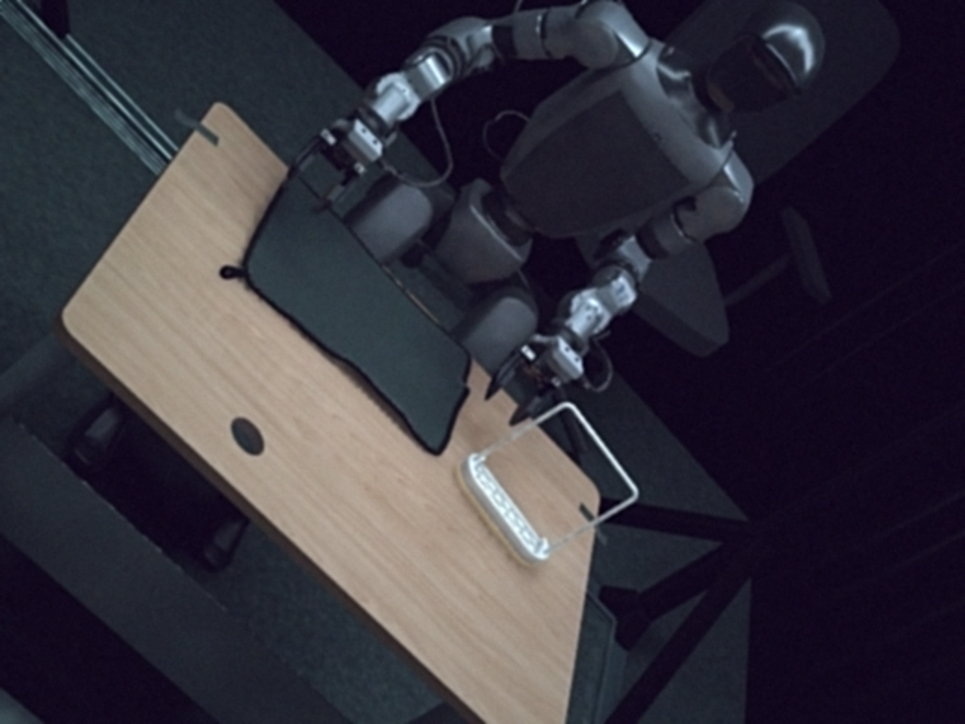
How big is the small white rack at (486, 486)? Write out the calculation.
True size ≈ 18.8 cm
Edge pixels: (485, 521), (604, 445)
Size in pixels = √((604 - 485)² + (521 - 445)²) = 141 px
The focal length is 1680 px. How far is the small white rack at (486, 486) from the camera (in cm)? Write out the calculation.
Depth = focal length · true size / size in pixels = 1680 · 18.8 / 141 = 224.0 cm
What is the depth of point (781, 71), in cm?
211.3
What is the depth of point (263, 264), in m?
2.080
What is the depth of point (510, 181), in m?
2.351
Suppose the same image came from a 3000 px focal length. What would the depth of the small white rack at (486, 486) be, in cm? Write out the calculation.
Depth = focal length · true size / size in pixels = 3000 · 18.8 / 141 = 400.0 cm
